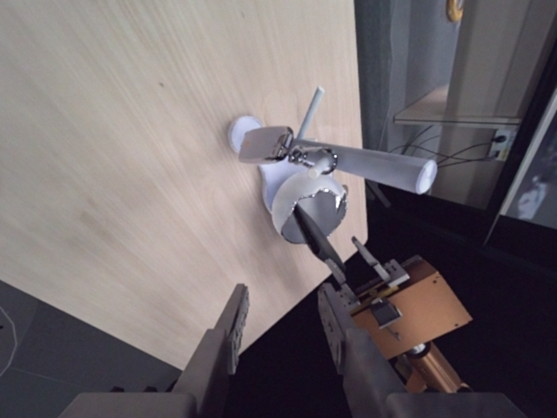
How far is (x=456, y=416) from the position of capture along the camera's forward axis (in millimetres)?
41

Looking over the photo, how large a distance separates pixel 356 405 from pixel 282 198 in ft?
0.846

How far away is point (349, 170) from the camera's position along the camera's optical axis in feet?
0.488

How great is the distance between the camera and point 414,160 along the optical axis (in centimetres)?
11.3

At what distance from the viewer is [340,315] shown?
0.285ft

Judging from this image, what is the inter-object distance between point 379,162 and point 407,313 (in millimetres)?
229

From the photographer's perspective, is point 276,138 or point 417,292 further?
point 417,292

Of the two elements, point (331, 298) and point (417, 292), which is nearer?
point (331, 298)

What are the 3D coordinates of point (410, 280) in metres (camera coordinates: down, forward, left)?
(0.090, 0.250, -0.165)

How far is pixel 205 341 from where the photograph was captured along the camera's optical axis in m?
0.067

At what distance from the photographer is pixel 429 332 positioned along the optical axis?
256 mm

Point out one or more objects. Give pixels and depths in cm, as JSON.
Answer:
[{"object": "white peg stand", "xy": [352, 162], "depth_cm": 14.3}, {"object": "white car key fob", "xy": [258, 151], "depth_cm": 20.9}]

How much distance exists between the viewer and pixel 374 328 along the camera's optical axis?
264 mm

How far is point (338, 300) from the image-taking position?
97 millimetres

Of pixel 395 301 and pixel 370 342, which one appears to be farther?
pixel 395 301

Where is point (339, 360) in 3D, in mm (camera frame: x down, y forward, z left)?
(57, 75, -23)

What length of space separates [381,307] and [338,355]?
0.186 meters

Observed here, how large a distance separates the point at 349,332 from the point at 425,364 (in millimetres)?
310
